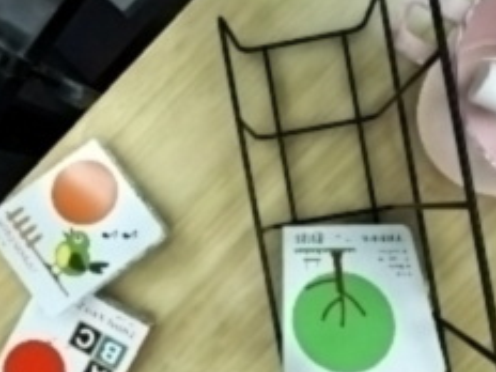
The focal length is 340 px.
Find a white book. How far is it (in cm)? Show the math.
Position in the image: (355, 338)
Edge pixels: (282, 307), (429, 303)
Size in pixels = sqrt((429 - 282)**2 + (307 - 303)**2) = 147 px
True size ~ 9.0 cm
Depth = focal length * true size / size in pixels = 340 * 9.0 / 147 = 20.8 cm
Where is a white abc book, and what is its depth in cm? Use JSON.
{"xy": [75, 362], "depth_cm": 25.1}
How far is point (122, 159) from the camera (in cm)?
26.0
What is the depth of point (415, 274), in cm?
21.8
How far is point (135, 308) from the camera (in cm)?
26.2
